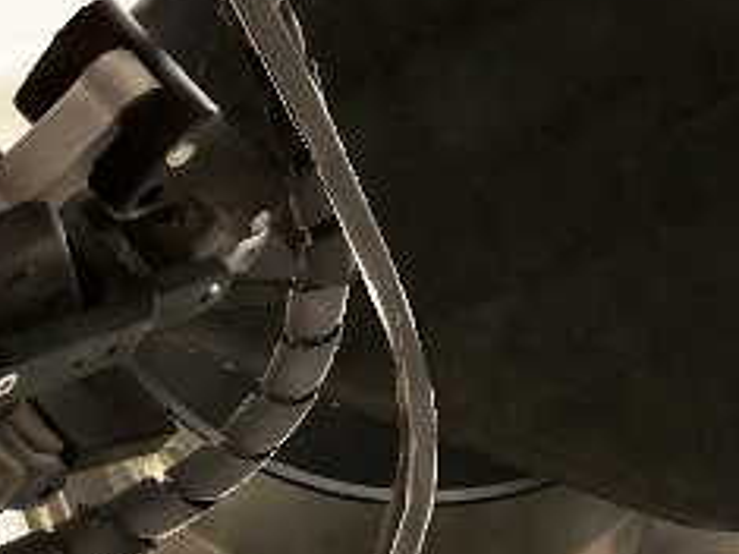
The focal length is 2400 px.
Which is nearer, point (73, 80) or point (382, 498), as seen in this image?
point (73, 80)

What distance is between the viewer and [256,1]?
1.022 ft

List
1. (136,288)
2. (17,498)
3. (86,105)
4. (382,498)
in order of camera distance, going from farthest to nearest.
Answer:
(382,498)
(17,498)
(136,288)
(86,105)

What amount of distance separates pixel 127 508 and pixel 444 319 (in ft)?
0.401

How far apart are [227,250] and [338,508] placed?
0.396ft

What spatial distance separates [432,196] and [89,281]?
6.99 inches

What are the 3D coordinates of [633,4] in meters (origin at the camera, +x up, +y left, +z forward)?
(0.066, -0.064, 0.585)

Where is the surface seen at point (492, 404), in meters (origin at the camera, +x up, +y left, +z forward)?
(-0.028, -0.027, 0.531)

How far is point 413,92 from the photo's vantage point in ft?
1.898

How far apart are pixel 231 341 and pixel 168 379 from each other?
0.314 feet

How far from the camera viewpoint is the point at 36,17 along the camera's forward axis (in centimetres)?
181.3

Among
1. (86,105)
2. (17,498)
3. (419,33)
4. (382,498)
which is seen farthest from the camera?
(419,33)

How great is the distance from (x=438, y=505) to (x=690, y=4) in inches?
5.54

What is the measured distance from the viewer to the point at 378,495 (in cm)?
52.4

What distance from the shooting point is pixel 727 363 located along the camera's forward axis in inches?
21.24

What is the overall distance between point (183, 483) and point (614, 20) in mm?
195

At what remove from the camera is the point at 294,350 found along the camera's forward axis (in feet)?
1.426

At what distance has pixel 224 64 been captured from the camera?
0.575 metres

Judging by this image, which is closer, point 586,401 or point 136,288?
point 136,288

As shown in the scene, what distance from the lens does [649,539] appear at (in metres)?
0.679

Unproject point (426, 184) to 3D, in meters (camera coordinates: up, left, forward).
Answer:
(0.022, -0.013, 0.569)

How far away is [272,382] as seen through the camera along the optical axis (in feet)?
1.441

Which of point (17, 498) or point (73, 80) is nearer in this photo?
point (73, 80)
